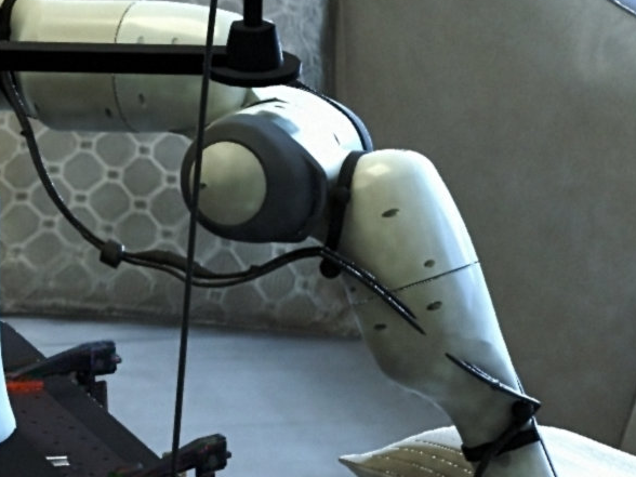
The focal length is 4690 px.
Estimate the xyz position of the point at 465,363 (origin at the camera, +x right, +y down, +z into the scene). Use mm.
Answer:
(119, 101, 3792)

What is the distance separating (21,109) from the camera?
393.0cm

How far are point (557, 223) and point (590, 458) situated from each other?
0.729 m

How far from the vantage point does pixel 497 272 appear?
512.3 cm

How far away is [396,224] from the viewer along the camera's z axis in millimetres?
3770

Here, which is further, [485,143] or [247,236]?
[485,143]

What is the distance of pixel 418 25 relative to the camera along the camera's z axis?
5329mm

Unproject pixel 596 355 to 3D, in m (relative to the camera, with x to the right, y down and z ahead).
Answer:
(0.295, 0.124, 4.962)

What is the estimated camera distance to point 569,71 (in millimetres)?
5063

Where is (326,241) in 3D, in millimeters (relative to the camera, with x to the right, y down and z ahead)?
(7, 3, 3802)

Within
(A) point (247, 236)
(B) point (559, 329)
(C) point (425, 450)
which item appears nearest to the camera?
(A) point (247, 236)

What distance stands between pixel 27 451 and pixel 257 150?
432mm

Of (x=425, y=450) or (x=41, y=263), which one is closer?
(x=425, y=450)

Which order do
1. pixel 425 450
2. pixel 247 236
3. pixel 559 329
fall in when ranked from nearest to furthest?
pixel 247 236 < pixel 425 450 < pixel 559 329

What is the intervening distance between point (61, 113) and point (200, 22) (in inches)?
5.69

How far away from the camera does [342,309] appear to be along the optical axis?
535.3 cm

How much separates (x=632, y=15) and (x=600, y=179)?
0.595 feet

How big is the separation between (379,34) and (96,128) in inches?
60.82

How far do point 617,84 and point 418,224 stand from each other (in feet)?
4.125

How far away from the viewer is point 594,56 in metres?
5.037

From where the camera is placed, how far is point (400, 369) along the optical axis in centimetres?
379.4

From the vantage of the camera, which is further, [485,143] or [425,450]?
[485,143]

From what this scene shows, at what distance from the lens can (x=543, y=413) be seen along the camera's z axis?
504.2cm
